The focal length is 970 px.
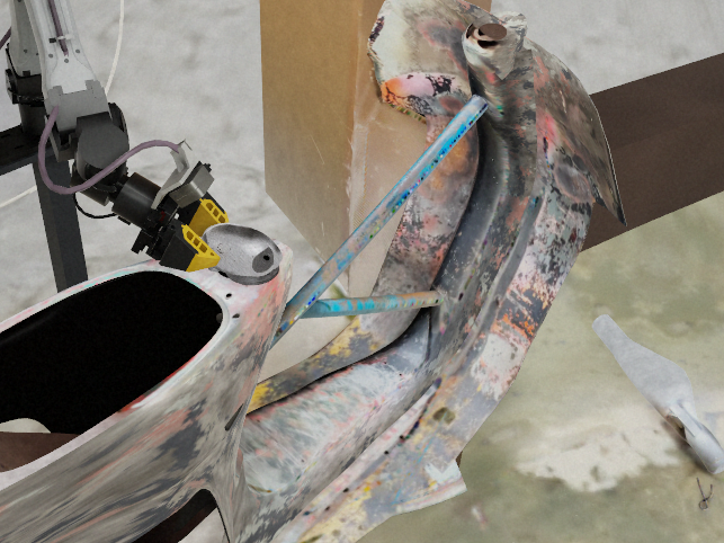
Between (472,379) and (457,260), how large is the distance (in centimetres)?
22.1

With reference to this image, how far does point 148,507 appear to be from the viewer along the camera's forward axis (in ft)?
3.779

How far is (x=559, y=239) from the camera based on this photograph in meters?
1.627

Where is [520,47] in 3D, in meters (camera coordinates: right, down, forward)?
(0.234, -0.329, 1.423)

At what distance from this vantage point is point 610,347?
1.994 metres

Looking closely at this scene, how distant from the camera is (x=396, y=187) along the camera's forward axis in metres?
1.444

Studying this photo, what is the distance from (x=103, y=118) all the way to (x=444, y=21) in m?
0.629

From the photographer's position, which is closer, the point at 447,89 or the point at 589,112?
the point at 589,112

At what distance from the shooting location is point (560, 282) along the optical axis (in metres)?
1.616

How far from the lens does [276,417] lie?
158.4 centimetres

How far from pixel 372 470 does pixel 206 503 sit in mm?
322

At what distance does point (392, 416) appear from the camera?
1683 millimetres

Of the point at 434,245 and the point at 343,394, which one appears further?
the point at 434,245

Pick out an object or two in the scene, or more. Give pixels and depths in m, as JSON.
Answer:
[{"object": "rounded grey metal component", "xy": [248, 264], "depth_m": 1.198}]

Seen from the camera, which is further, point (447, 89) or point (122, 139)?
point (447, 89)

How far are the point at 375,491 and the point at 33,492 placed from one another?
690 mm

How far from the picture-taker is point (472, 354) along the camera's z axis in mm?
1748

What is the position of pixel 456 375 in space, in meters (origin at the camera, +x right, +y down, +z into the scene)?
(0.171, 0.189, 1.745)
